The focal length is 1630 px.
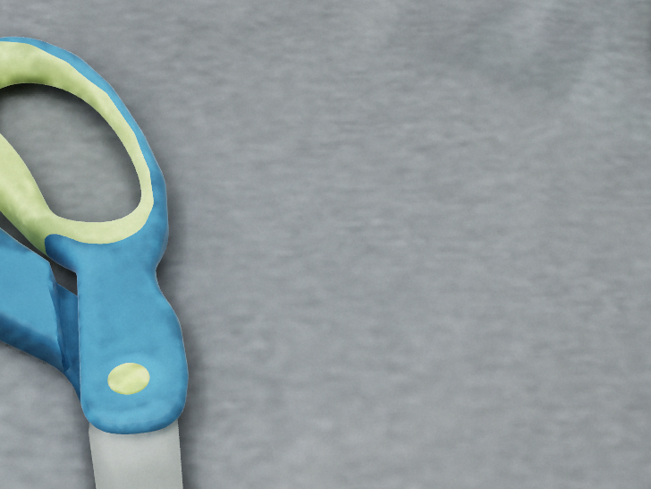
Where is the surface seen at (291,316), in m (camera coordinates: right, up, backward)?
(-0.007, -0.015, -0.342)

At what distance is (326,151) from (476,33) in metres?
0.059

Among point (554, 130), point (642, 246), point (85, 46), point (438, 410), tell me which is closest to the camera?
point (438, 410)

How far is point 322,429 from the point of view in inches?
12.61

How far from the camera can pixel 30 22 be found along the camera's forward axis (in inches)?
16.47

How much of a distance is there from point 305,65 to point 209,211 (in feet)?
0.189

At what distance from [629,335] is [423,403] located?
4.7 cm

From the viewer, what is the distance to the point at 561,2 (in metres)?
0.425

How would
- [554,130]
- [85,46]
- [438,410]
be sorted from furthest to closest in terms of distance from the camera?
[85,46], [554,130], [438,410]

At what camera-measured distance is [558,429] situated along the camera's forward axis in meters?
0.320

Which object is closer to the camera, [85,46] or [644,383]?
[644,383]

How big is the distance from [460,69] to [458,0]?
3.0cm

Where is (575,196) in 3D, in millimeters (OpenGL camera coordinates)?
(57, 11, -370)

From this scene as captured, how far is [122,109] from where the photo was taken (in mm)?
374

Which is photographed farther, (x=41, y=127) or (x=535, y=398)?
(x=41, y=127)

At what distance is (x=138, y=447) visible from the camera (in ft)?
1.011

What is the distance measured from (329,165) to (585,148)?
0.196 feet

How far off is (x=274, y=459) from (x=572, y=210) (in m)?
0.096

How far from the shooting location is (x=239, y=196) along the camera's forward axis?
0.370m

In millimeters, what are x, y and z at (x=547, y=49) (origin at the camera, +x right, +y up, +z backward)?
(56, 49, -410)

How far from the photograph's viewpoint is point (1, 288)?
33.5 centimetres

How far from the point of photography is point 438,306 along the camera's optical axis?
345mm
